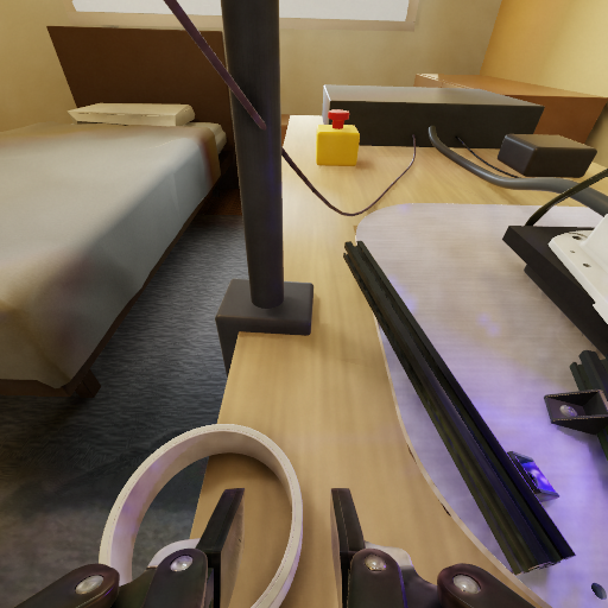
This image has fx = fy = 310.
### Move the jaws to point at the surface at (x=506, y=355): how far each way? Give it in meters. Tell me briefly.
About 0.160 meters right and 0.056 meters up.

### Horizontal and vertical move so the jaws point at the surface at (x=590, y=525)? Give it in meters. Tell me briefly.
0.147 meters right and 0.024 meters down, then it's aligned.

### Which gripper-frame move puts the fingers right at the surface at (x=295, y=586)? Give it in meters. Tell me briefly.
About 0.002 meters right, 0.042 meters down and 0.028 meters forward.

